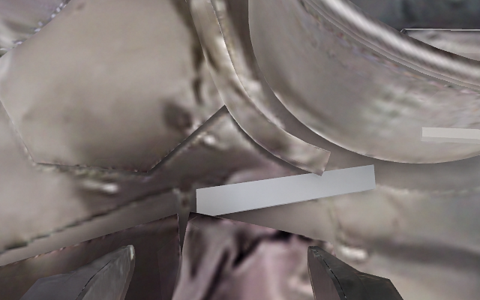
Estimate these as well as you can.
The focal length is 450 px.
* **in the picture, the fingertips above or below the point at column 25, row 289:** Above.
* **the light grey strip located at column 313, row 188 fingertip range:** 3.0 inches.
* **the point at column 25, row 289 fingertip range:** 3.6 inches.
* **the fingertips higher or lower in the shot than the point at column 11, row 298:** Higher.
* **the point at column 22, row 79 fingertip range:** 5.2 inches.
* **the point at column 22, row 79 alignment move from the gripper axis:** Left: 3.7 inches; up: 1.9 inches.
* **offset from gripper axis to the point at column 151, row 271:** Left: 1.2 inches; down: 1.0 inches.
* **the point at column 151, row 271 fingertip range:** 2.2 inches.
